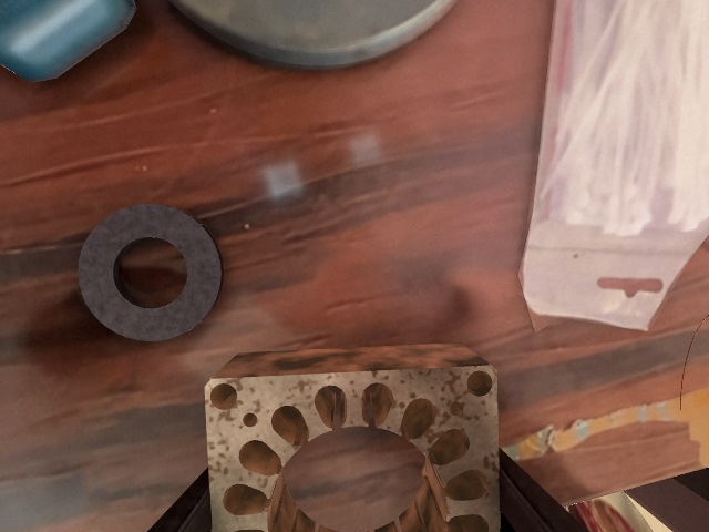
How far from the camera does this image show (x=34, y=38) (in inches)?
3.65

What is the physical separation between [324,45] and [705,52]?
0.153 m

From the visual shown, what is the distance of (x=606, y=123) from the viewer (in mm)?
117

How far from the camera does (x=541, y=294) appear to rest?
12.3cm

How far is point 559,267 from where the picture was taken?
0.123 meters

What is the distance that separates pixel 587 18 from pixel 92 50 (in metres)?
0.185

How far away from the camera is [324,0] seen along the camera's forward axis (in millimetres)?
107

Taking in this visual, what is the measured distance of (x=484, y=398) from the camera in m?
0.074

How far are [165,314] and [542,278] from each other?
15.0cm

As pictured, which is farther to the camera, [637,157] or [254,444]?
[637,157]

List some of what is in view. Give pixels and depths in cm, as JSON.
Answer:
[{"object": "dark grey ring", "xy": [184, 318], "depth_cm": 11.3}]

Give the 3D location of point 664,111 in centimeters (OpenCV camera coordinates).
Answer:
(12.4, -6.2, 11.8)

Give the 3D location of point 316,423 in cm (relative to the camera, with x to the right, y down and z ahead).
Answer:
(-0.9, 3.9, 7.3)

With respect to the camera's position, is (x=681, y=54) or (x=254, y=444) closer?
(x=254, y=444)

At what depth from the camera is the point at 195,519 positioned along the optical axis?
2.58 inches

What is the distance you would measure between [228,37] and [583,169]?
14.4cm

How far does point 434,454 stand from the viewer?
7.8cm
